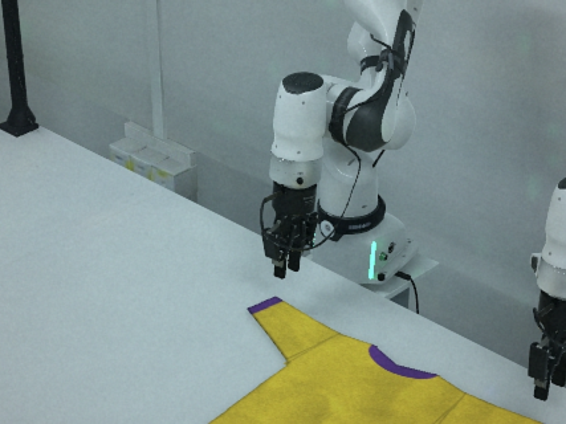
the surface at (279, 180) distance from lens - 2.78 m.
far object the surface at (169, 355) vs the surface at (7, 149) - The surface at (7, 149).
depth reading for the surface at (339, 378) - 2.70 m.
